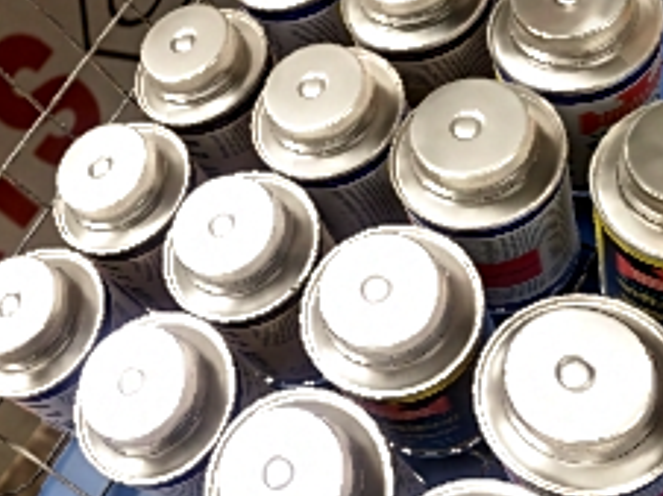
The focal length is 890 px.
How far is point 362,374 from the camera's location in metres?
0.315

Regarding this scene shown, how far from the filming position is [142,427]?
0.309 m

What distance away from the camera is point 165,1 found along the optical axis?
110.8 cm

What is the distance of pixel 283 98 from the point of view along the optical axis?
1.176ft

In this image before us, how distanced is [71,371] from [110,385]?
3.8 cm

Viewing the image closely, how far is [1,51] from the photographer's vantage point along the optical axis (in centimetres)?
93.0

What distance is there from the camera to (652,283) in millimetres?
325

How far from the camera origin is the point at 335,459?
0.934 ft

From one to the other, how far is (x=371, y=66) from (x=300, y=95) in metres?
0.039

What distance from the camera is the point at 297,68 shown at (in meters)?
0.363

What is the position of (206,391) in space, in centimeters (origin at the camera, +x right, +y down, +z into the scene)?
(-4.6, 5.3, 32.7)

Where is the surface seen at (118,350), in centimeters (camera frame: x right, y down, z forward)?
(-7.9, 3.8, 32.6)

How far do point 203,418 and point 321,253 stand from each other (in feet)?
0.255

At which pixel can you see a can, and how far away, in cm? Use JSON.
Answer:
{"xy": [177, 394], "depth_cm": 31.1}
